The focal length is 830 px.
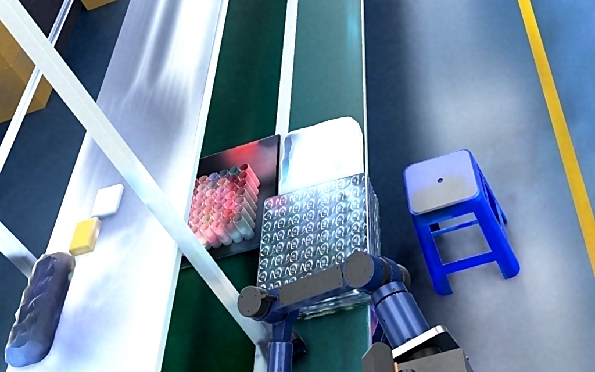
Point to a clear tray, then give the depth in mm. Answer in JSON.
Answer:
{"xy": [304, 309], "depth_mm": 2462}

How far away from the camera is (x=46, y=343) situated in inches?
80.94

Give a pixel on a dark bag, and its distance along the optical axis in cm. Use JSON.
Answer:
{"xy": [29, 324], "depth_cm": 209.2}

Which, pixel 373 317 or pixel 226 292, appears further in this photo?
pixel 373 317

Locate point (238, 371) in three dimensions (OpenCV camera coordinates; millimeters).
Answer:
(-176, 552, 2471)

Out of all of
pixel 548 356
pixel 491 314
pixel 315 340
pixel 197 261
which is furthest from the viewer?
pixel 491 314

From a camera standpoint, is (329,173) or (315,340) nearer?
(315,340)

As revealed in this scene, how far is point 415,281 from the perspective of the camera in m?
3.463

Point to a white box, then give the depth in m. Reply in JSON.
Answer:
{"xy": [113, 193], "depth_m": 2.396}

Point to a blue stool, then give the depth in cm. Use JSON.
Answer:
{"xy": [425, 213], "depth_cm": 307.6}

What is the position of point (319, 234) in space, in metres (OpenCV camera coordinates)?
(0.069, 0.149, 2.543)

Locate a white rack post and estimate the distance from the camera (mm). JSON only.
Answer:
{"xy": [124, 156], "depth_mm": 1965}

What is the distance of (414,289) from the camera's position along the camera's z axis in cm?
343.6

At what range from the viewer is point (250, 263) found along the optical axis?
108.76 inches

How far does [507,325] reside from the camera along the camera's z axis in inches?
123.58

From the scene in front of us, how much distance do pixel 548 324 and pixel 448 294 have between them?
426 millimetres

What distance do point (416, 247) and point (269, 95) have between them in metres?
0.916

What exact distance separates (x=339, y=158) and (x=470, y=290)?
924 millimetres

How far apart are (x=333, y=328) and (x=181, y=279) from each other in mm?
663

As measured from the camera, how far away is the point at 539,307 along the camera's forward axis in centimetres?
313.8

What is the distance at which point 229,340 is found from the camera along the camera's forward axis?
256.8cm

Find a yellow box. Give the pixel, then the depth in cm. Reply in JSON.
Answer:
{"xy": [81, 236], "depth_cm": 230.0}

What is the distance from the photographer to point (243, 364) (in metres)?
2.479
